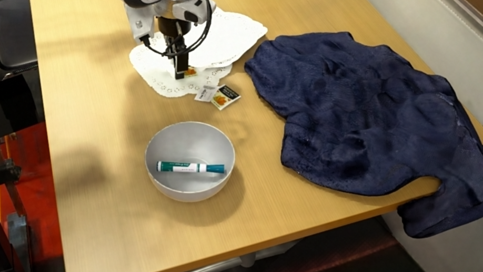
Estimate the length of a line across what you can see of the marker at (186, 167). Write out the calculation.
Real size ≈ 9.5 cm
Endpoints: (156, 166), (206, 168)
Size in the image = √((206 − 156)² + (168 − 166)²) = 50 px
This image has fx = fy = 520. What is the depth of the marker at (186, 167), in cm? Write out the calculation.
Depth = focal length × real size ÷ size in the image = 520 × 9.5 ÷ 50 = 98.8 cm
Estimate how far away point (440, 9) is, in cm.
126.3
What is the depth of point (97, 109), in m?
1.148
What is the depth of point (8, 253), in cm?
133.3
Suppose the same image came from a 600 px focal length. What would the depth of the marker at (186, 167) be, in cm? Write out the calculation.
Depth = focal length × real size ÷ size in the image = 600 × 9.5 ÷ 50 = 114.0 cm
